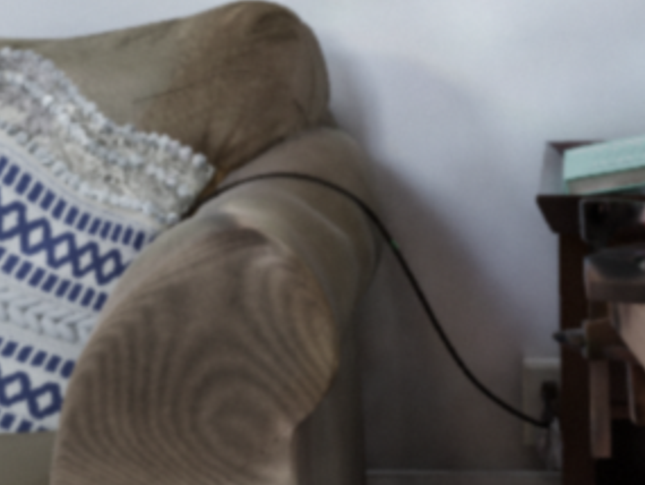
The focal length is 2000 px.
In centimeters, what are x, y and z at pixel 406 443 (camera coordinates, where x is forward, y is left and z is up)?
(295.4, -12.4, -29.7)

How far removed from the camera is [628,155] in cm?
259.8

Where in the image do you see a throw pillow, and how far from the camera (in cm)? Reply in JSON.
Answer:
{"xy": [19, 234], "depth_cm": 240.1}

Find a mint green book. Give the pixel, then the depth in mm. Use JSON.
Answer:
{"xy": [585, 173], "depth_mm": 2528}

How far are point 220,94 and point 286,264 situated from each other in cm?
64.6

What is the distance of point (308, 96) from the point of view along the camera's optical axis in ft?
8.680

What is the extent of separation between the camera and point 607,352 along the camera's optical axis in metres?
1.826

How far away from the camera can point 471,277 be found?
2.890 metres

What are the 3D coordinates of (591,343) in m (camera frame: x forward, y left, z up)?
(1.828, -0.247, -0.092)

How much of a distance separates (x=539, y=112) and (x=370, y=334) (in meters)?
0.411

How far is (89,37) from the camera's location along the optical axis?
2747 mm

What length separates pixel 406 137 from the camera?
286.3 cm

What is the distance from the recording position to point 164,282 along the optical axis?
1.975m

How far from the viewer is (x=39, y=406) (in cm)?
233.4
